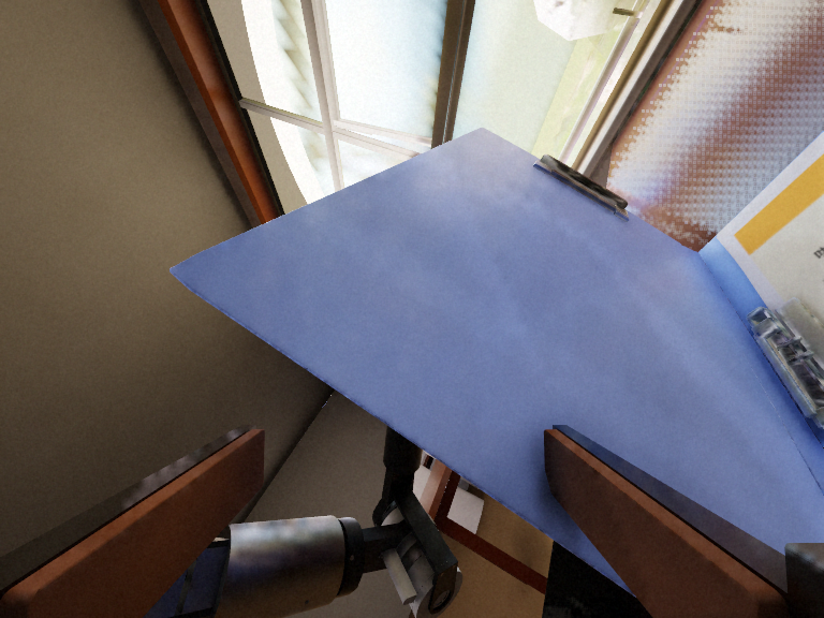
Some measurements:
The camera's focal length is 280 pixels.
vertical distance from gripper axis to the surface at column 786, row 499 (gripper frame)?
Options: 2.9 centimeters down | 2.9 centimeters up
2.9 centimeters down
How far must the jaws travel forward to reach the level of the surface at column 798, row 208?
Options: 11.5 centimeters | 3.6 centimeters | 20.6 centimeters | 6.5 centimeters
11.5 centimeters
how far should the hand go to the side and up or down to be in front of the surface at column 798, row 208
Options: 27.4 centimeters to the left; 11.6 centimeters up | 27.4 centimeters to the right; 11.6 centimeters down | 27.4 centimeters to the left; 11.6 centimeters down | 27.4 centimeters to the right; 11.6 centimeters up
27.4 centimeters to the right; 11.6 centimeters up
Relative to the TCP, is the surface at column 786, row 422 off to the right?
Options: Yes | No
Yes
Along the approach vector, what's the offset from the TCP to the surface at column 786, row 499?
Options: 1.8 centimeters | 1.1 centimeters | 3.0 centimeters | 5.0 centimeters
3.0 centimeters
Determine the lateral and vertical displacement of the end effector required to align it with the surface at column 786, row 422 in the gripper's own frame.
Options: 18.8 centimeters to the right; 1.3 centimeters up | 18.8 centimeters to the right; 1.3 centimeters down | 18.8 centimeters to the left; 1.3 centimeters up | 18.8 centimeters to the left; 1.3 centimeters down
18.8 centimeters to the right; 1.3 centimeters down
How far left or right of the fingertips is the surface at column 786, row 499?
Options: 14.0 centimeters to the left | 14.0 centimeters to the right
14.0 centimeters to the right
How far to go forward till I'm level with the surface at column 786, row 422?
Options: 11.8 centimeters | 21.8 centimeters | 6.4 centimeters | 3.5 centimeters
6.4 centimeters
